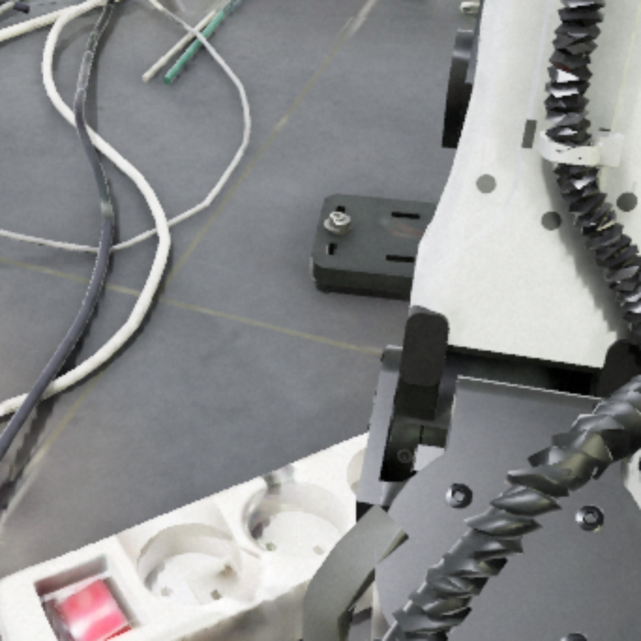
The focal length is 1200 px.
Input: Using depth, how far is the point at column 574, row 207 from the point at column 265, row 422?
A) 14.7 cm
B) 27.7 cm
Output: B) 27.7 cm
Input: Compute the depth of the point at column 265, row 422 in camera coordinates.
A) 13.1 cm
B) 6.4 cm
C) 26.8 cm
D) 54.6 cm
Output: D) 54.6 cm
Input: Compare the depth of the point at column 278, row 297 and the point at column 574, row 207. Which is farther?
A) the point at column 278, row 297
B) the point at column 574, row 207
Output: A) the point at column 278, row 297
